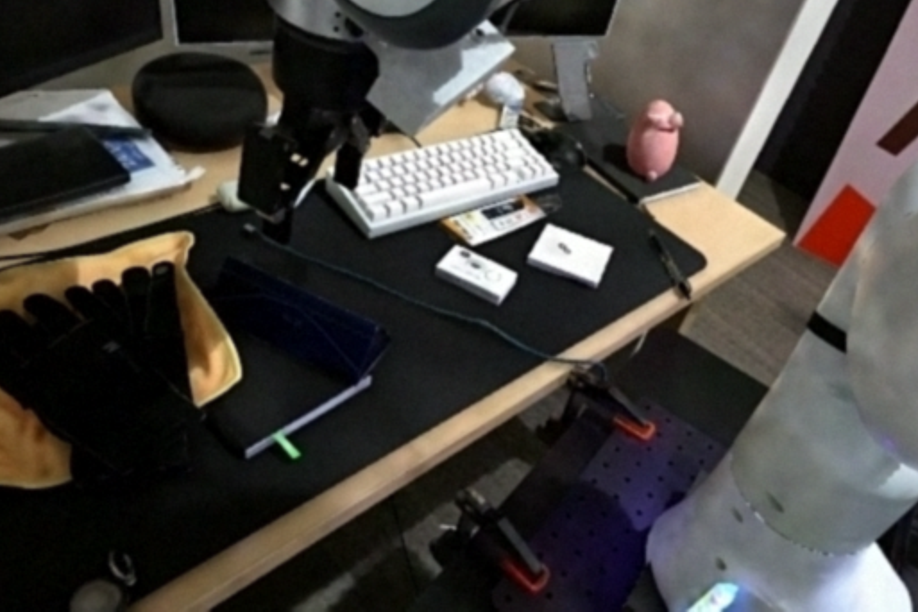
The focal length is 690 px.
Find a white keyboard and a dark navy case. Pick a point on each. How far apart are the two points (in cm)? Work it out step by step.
White keyboard: at (475, 181), depth ≈ 94.5 cm
Dark navy case: at (328, 351), depth ≈ 66.4 cm
Difference in the image plane ≈ 24.8 cm
Depth difference = 94.5 - 66.4 = 28.1 cm
Straight-line distance = √(difference in the image plane² + depth difference²) = √(24.8² + 28.1²) = 37.5 cm
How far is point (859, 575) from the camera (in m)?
0.494
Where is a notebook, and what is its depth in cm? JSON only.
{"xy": [260, 419], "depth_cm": 62.0}
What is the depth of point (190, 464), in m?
0.592
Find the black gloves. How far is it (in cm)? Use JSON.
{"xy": [129, 367], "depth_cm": 60.5}
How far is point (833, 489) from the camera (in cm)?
43.0
